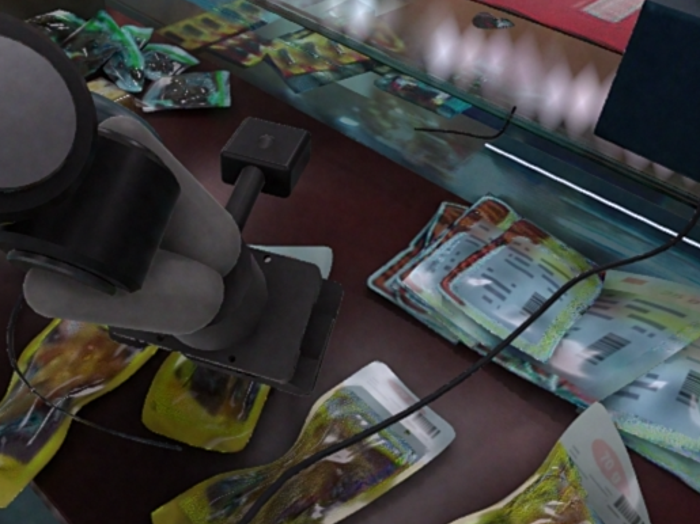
farther from camera: pixel [552, 424] or the yellow snack packet at [12, 436]? Pixel [552, 424].
farther from camera: pixel [485, 277] or pixel [412, 444]? Pixel [485, 277].
farther from camera: pixel [347, 231] or pixel [674, 242]? Pixel [347, 231].
Guess how far pixel [465, 293] is from the lens. ~477 millimetres.
